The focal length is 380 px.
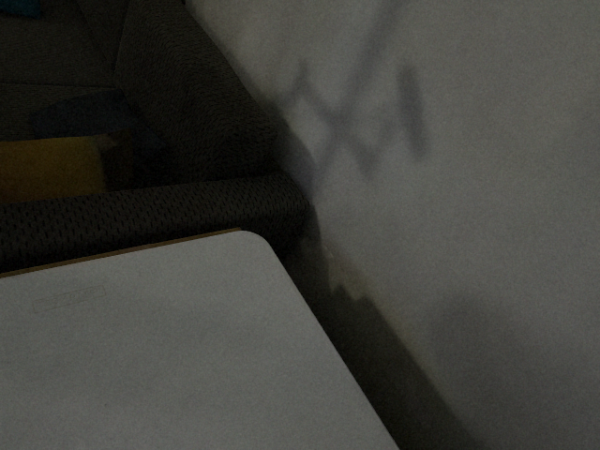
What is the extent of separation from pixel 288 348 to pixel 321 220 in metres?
0.381

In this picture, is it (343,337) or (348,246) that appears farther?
(343,337)

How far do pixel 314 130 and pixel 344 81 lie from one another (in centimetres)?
12.9

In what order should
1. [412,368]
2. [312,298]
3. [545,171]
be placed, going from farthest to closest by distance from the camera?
[312,298] > [412,368] > [545,171]

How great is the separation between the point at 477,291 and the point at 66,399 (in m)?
0.552

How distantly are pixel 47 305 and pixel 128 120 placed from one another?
593 mm

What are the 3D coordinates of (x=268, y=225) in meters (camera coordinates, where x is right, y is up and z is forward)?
(-0.067, -0.001, 0.822)

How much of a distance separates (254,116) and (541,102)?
0.523m

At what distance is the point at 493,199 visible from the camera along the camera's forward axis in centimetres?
54.4

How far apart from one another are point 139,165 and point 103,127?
0.437 feet

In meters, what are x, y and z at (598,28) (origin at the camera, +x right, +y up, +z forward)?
(0.328, 0.216, 0.422)

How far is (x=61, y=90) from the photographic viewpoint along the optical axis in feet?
3.619

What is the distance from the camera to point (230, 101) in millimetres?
818

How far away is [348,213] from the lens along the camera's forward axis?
78.5 centimetres

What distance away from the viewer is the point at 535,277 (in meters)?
0.516

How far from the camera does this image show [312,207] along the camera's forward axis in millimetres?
875

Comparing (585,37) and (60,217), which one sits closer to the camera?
(585,37)

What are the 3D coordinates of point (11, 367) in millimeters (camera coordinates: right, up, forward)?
(-300, -148, 401)

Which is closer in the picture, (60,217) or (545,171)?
(545,171)

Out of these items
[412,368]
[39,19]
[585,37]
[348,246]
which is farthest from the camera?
[39,19]

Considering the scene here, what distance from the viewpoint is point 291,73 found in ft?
2.816

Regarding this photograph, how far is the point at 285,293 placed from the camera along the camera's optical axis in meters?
0.591

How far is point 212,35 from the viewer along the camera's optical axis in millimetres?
1116
